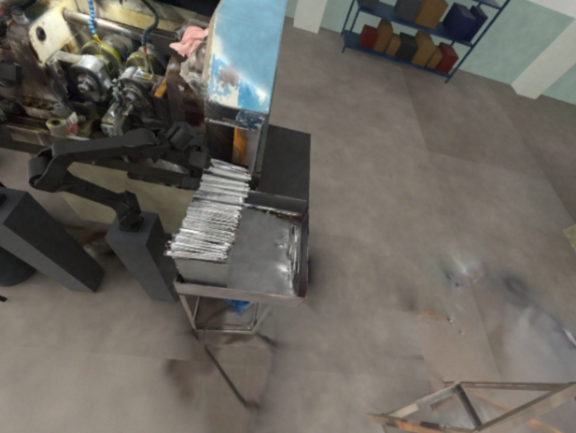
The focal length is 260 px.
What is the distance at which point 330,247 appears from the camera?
2.15 meters

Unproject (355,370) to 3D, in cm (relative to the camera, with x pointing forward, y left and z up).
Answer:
(170.5, -44.0, -99.9)

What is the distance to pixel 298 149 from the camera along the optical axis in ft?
5.32

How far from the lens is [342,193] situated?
8.177 ft

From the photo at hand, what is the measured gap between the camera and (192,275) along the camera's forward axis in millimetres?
877

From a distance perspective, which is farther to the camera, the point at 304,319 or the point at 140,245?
the point at 304,319

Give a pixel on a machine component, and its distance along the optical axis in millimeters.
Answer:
[135,82], 1059 millimeters

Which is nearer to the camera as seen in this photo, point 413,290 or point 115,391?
point 115,391

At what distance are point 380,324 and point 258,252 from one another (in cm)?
128.8

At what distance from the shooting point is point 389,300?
201.8 cm

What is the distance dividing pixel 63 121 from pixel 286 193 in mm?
996

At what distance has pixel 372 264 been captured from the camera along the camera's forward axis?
2154 millimetres

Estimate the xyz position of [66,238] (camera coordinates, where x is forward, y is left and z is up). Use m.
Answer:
(1.260, 1.040, -0.107)

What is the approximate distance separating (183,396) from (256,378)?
1.313 ft

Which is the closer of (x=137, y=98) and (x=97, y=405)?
(x=137, y=98)

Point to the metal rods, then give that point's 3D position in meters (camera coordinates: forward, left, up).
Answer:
(206, 256), at (0.742, 0.225, -0.113)

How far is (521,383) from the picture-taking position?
1.32m

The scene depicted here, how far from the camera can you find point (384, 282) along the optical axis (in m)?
2.09

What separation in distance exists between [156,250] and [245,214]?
1.319 ft

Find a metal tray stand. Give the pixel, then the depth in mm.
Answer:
[266, 272], 1074 mm
